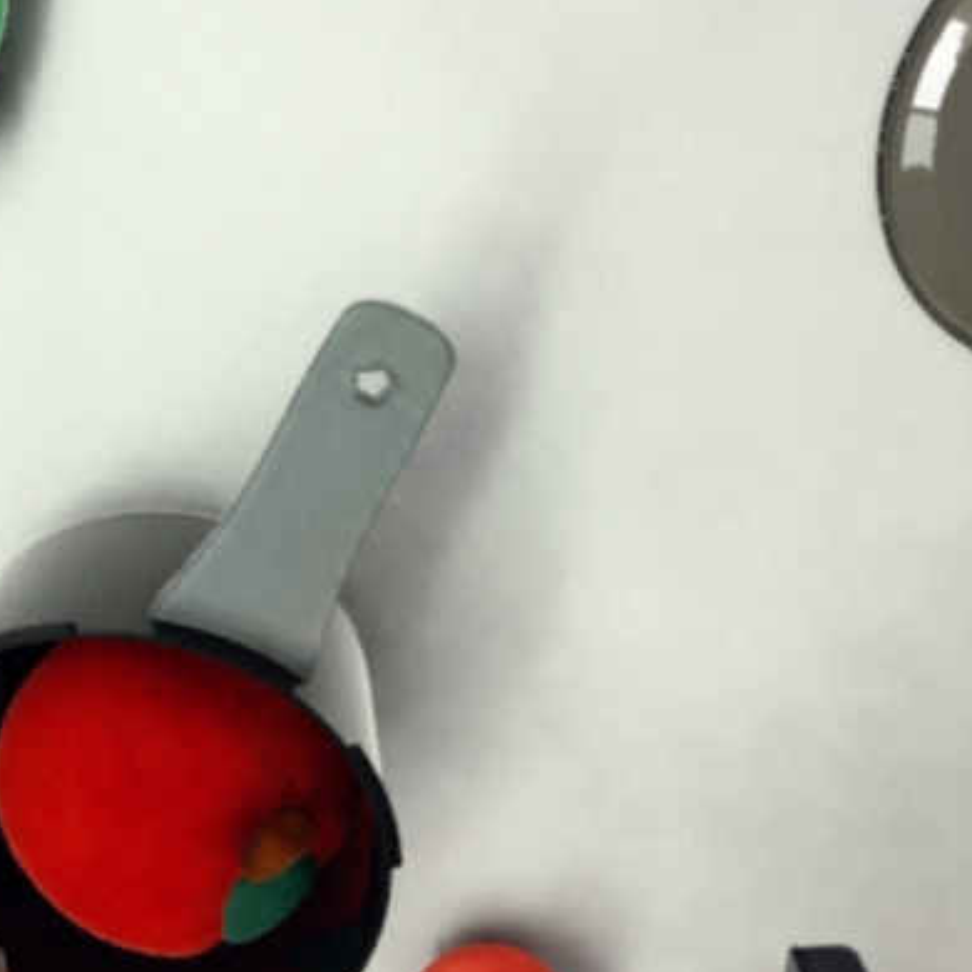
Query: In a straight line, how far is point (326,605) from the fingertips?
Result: About 82 mm straight-line.
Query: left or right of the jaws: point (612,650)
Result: It's right for point (612,650).
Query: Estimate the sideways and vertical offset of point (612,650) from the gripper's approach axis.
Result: It's 59 mm right and 59 mm down.
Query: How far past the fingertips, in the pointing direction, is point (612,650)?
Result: 155 mm from the fingertips.
